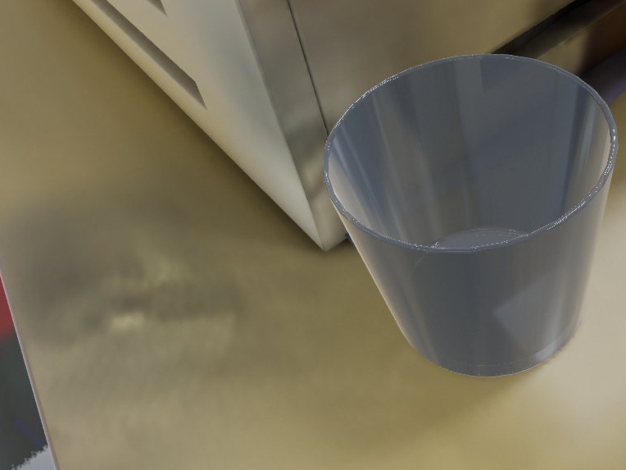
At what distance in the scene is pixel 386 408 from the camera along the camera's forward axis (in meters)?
0.142

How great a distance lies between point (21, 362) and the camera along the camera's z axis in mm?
332

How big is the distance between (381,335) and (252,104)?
5.0 cm

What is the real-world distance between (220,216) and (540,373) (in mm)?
80

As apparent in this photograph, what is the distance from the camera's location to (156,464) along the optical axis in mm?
146

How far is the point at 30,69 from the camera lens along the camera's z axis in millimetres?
251

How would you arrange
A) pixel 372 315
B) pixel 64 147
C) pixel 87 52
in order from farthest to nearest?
pixel 87 52 → pixel 64 147 → pixel 372 315

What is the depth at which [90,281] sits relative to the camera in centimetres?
18.1

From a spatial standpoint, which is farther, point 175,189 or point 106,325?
point 175,189

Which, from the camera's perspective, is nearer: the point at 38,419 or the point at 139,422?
the point at 139,422

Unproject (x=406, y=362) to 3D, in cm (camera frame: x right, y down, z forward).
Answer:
(1.7, 2.3, 14.7)

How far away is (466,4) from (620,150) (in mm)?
47

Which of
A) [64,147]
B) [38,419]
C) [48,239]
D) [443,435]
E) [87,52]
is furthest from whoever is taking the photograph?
[38,419]

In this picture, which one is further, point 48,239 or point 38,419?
point 38,419

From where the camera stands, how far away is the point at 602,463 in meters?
0.127

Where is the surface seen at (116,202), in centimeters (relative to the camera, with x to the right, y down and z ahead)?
(-4.8, -0.8, 19.8)

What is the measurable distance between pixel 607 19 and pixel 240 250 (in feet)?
0.314

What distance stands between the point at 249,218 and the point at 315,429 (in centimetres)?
5.7

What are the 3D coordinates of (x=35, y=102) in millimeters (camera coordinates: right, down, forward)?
(-82, -39, 238)

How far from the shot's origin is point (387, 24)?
5.71 inches

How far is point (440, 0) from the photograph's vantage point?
14.9cm

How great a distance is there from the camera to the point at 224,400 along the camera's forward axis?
15.1 centimetres
